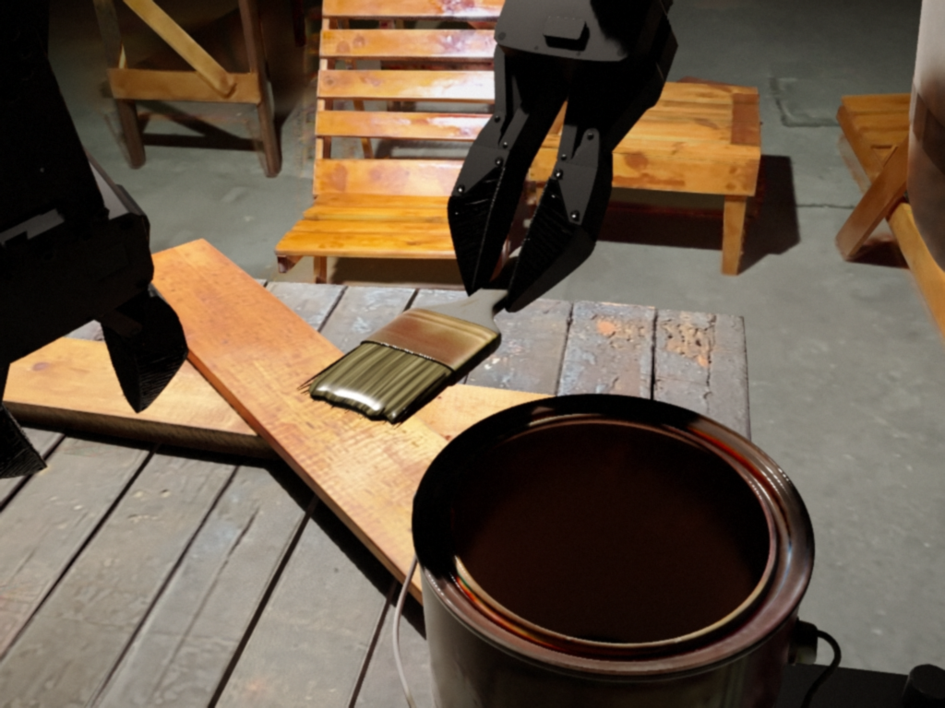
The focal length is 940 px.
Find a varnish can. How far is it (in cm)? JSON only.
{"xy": [663, 543], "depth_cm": 51.8}
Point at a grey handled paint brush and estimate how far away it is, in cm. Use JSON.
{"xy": [389, 387], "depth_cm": 40.0}
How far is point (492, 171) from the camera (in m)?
0.488
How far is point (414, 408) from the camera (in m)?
0.392
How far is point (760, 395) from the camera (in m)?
2.196
